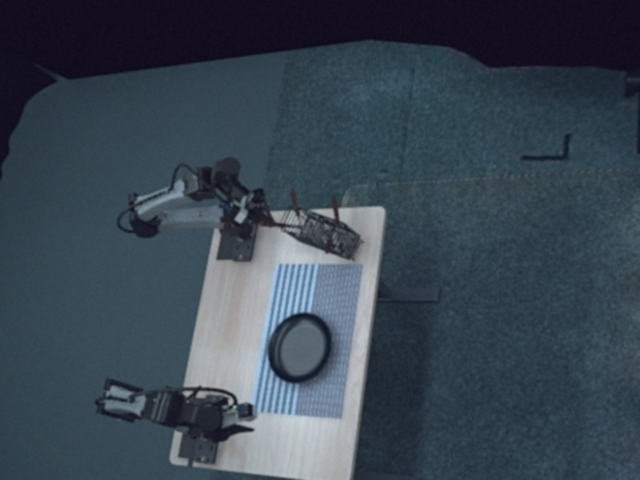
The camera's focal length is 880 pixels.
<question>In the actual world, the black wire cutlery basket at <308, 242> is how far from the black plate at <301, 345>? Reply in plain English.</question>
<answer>Around 0.30 m, point to point.</answer>
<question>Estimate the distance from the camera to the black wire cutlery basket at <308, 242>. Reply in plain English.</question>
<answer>2.58 m or so.</answer>
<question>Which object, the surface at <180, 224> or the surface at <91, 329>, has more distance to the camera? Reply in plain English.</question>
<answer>The surface at <91, 329> is further.</answer>
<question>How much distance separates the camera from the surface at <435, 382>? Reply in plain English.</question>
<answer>About 3.05 m.</answer>
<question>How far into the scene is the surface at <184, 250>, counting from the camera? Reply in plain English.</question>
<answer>3.77 m.</answer>
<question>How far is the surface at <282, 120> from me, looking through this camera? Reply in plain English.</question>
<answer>It's about 3.78 m away.</answer>
